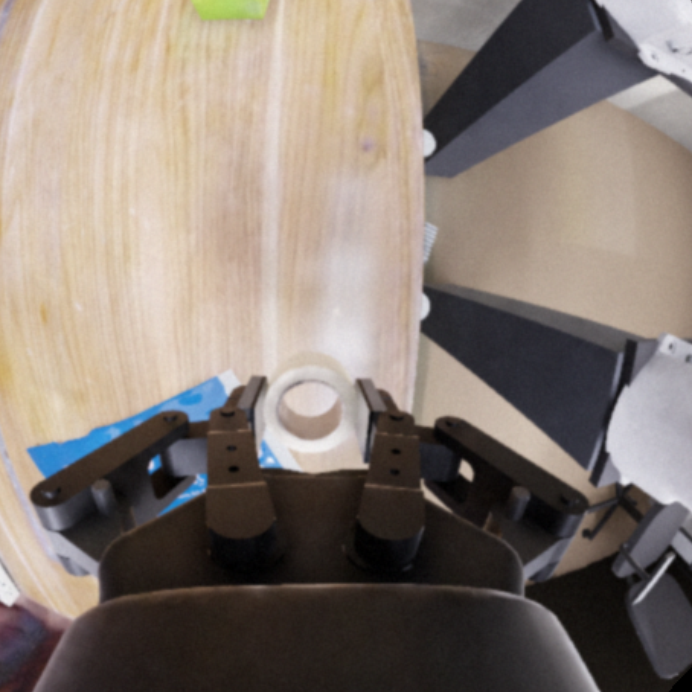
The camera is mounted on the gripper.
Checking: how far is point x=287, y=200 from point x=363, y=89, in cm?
10.7
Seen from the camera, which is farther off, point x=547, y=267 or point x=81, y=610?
point x=547, y=267
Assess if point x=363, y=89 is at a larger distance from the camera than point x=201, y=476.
No
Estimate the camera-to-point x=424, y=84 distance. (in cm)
95.0
